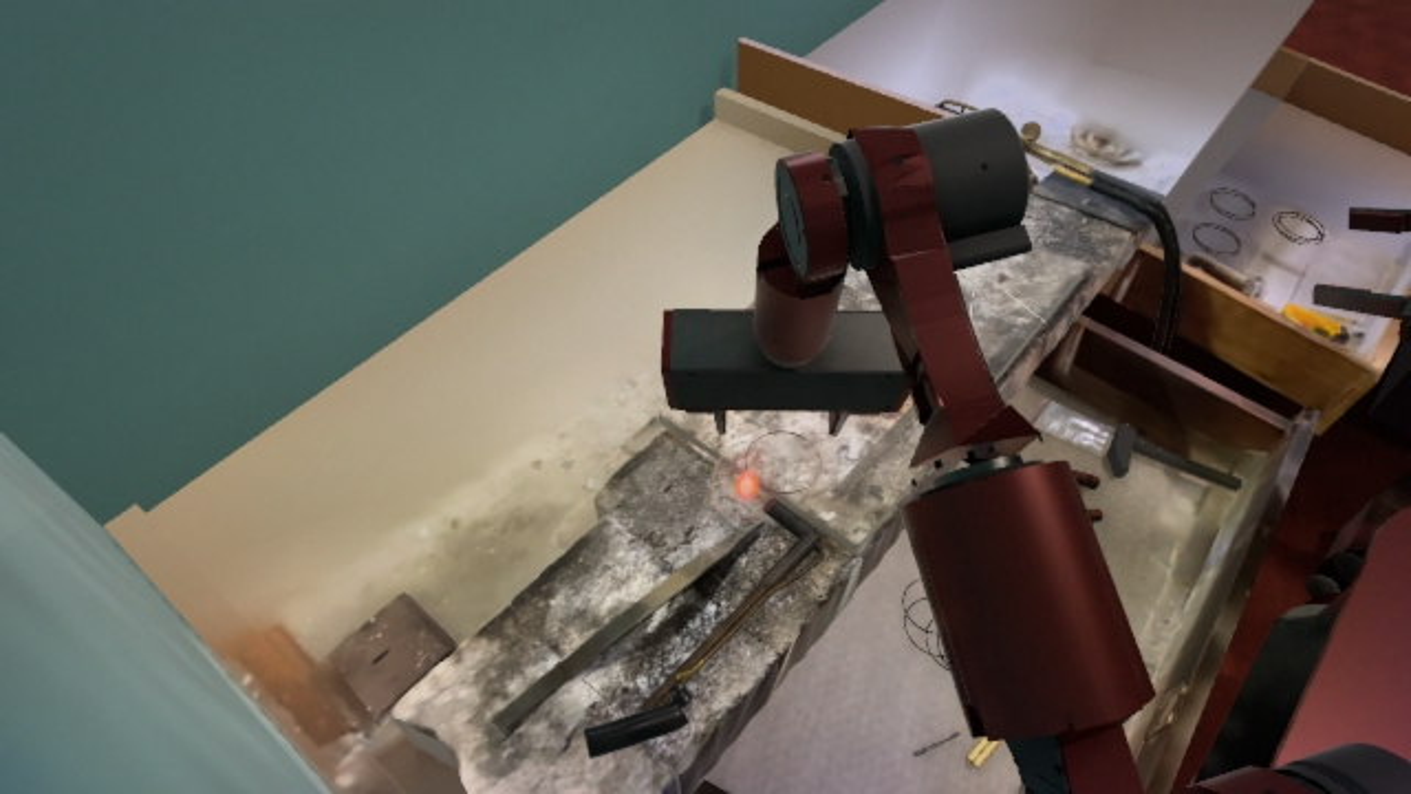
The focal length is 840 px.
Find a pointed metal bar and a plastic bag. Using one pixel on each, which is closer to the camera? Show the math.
Pointed metal bar: at (602, 649), depth ≈ 57.5 cm
Plastic bag: at (1081, 424), depth ≈ 95.4 cm
Compare the depths: 57.5 < 95.4
Closer to the camera: pointed metal bar
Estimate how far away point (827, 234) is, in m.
0.364
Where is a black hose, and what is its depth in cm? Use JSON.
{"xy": [1160, 327], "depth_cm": 95.4}
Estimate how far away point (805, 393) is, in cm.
54.8
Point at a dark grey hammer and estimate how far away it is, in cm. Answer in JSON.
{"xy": [1121, 464], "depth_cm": 90.2}
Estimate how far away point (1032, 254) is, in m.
0.839
